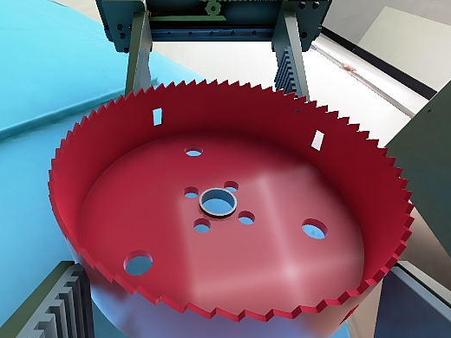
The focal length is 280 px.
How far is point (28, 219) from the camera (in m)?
0.154
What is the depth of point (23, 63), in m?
0.256
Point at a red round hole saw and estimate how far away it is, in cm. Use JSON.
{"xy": [144, 173], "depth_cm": 13.3}
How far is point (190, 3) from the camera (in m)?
0.183
